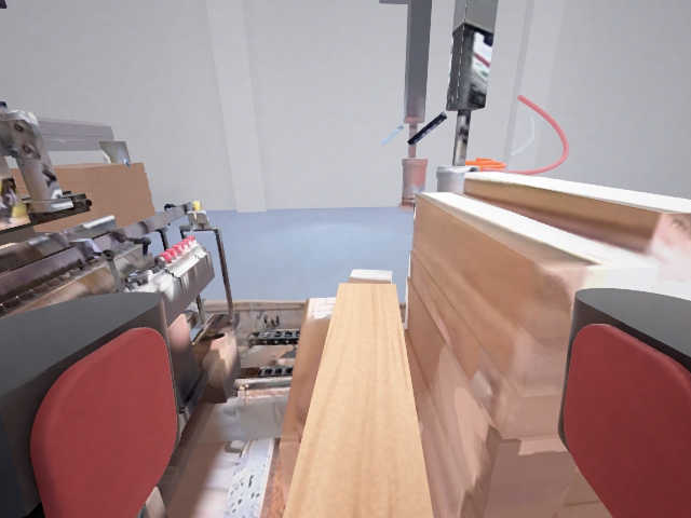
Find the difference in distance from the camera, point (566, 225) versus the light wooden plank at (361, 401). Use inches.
1.3 in.
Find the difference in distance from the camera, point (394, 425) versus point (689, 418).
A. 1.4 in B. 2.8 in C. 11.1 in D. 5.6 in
B
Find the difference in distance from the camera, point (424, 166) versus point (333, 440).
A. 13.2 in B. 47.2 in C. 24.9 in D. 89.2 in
C
